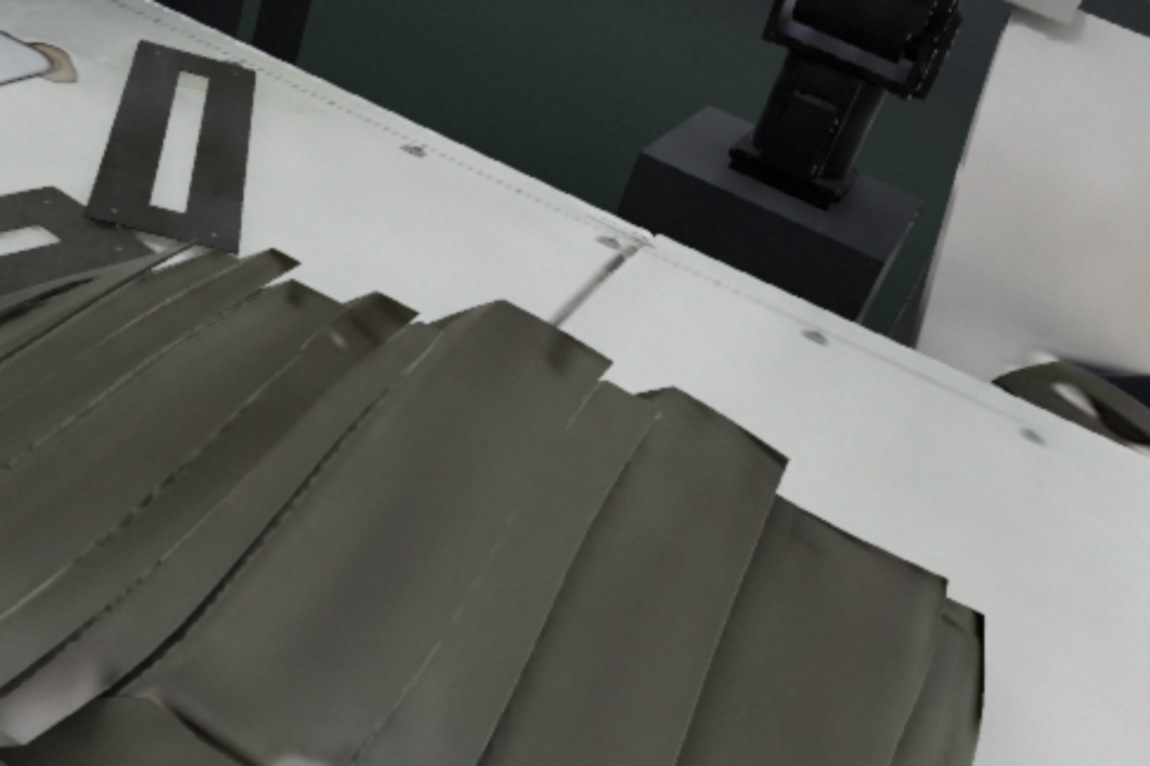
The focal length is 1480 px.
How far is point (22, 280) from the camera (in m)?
0.472
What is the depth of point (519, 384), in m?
0.423
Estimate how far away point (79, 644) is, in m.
0.300
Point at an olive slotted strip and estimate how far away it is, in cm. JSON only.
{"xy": [228, 88], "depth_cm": 66.7}
